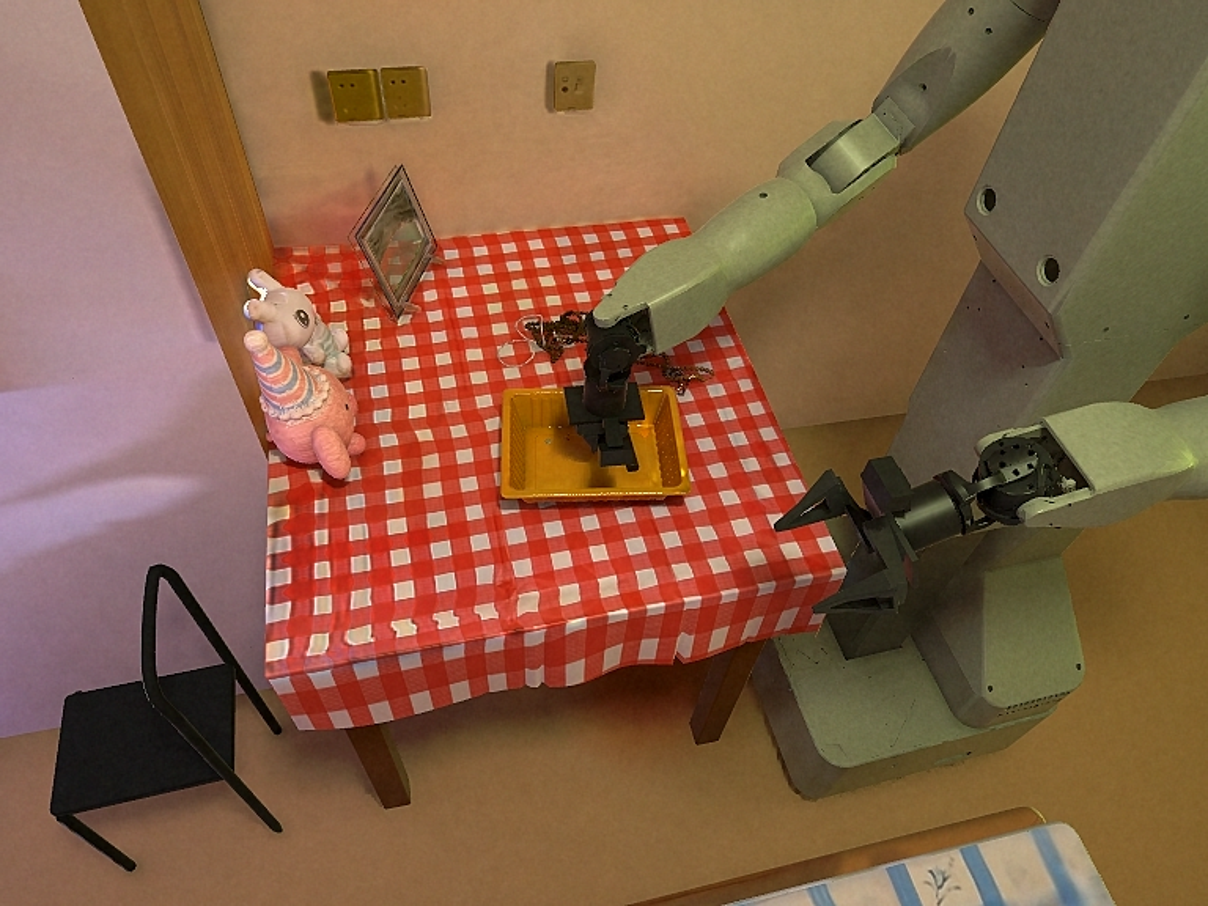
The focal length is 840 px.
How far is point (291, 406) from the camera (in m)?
1.108
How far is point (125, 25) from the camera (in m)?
0.841
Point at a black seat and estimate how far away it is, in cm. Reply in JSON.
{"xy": [145, 724], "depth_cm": 136.3}
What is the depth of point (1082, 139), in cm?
77.7
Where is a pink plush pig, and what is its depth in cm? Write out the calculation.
Position in the image: (302, 427)
Edge pixels: (269, 441), (323, 368)
Size in pixels = √((323 - 269)² + (441 - 368)²) = 91 px
True size ≈ 13.1 cm
Depth = focal length · true size / size in pixels = 840 · 13.1 / 91 = 120.9 cm
